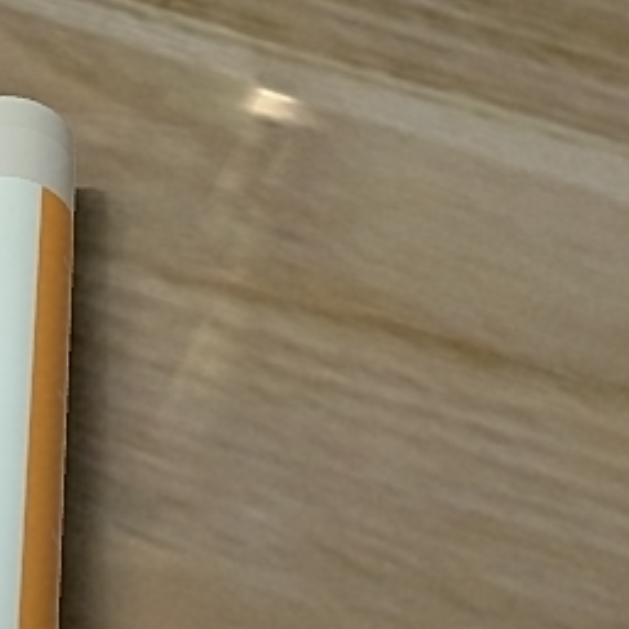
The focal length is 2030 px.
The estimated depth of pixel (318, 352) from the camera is eleven inches.
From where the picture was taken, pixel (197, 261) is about eleven inches away.
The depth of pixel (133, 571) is ten inches.
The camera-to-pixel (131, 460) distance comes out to ten inches.
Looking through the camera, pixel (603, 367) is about eleven inches away.
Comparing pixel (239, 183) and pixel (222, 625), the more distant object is pixel (239, 183).
